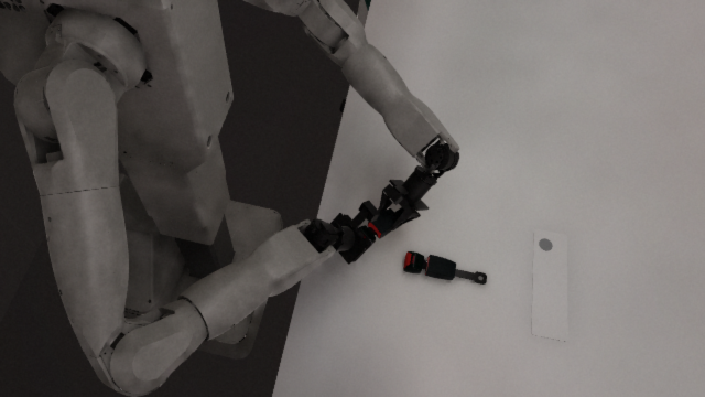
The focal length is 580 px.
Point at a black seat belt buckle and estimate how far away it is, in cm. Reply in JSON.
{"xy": [437, 269], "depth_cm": 145.6}
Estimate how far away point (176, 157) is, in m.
1.23
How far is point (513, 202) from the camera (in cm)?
160.8
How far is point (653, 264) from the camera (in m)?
1.54
